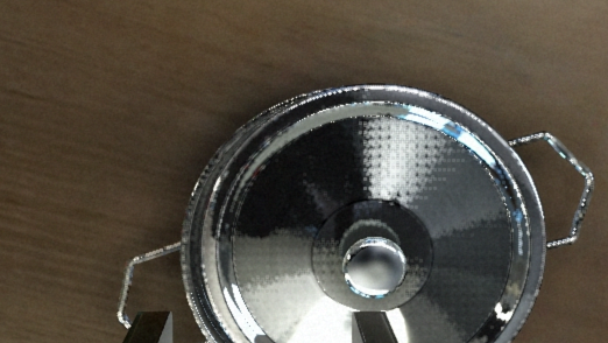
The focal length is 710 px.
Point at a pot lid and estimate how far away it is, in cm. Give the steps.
Location: (411, 230)
Edge pixels: (203, 280), (541, 201)
Size in the image = √((541 − 203)² + (280 − 201)²) = 347 px
Physical size ≈ 9.8 cm
Distance = focal length × physical size / size in the image = 710 × 9.8 / 347 = 20.1 cm
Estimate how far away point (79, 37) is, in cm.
22.4
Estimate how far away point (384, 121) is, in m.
0.198
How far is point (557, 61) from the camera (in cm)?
22.4
